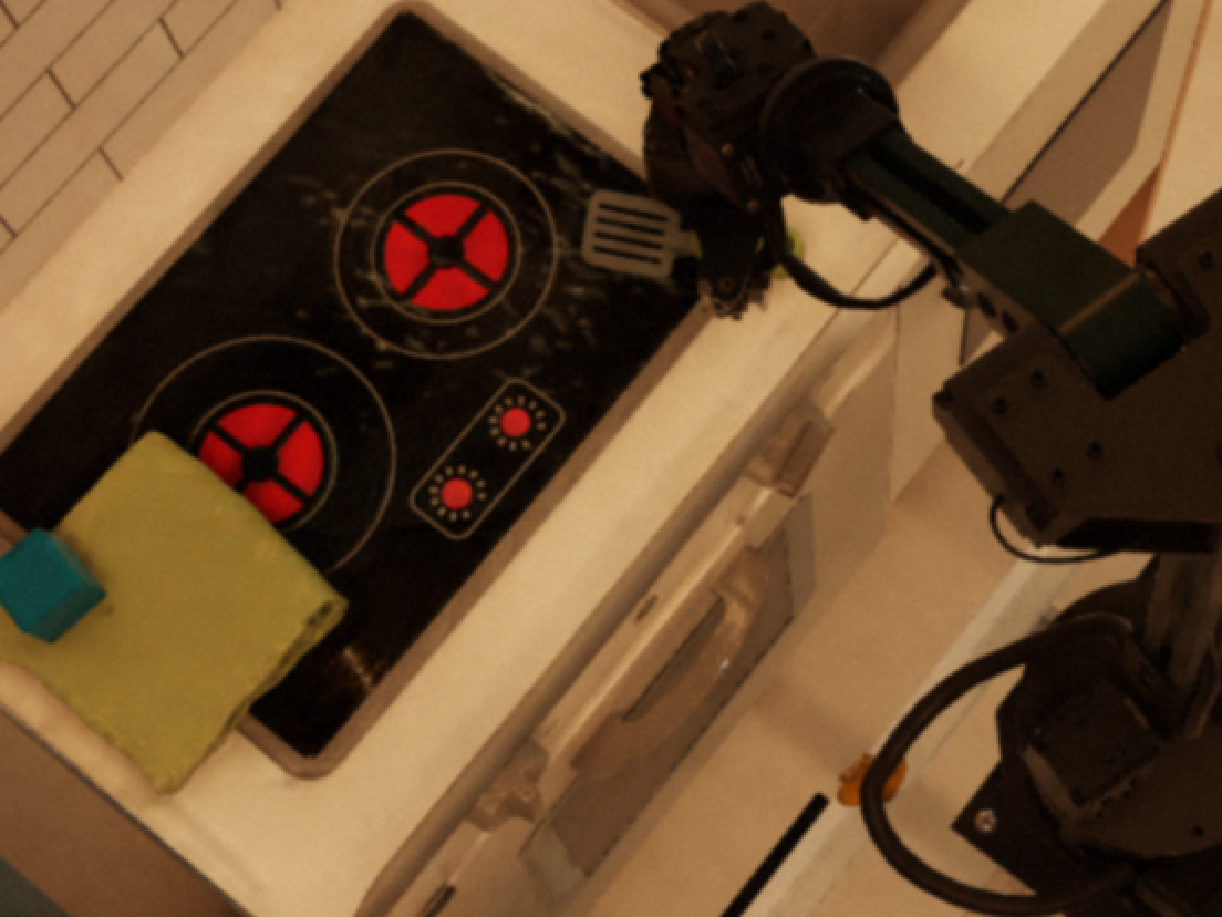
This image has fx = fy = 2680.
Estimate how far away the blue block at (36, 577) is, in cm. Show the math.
Real size ~ 4.0 cm
Endpoints: (11, 547), (74, 624)
Size in pixels = sqrt((74 - 11)**2 + (624 - 547)**2) = 99 px
Distance from the camera = focal length * real size / size in pixels = 2680 * 4.0 / 99 = 108.3 cm
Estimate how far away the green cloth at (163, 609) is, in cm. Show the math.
Real size ~ 10.3 cm
Endpoints: (71, 707), (258, 509)
Size in pixels = sqrt((258 - 71)**2 + (707 - 509)**2) = 272 px
Distance from the camera = focal length * real size / size in pixels = 2680 * 10.3 / 272 = 101.5 cm
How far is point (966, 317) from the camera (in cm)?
135.1
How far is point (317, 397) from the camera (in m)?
1.08
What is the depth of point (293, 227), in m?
1.10
